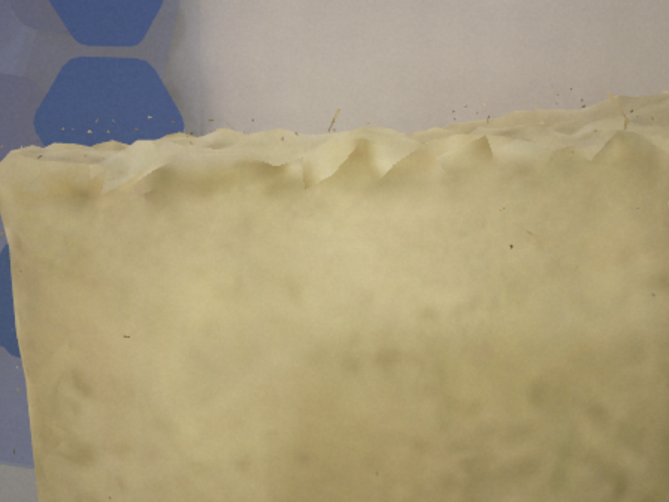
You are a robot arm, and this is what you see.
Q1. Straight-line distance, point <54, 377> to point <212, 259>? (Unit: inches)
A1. It comes to 0.7 in.

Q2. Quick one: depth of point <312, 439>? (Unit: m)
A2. It's 0.078 m away.

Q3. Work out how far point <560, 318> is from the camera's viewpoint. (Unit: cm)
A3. 7.9 cm from the camera.

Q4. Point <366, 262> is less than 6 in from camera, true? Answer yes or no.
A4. yes

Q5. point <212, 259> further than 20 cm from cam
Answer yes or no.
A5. no

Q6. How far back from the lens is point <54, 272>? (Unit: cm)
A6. It's roughly 8.4 cm from the lens.

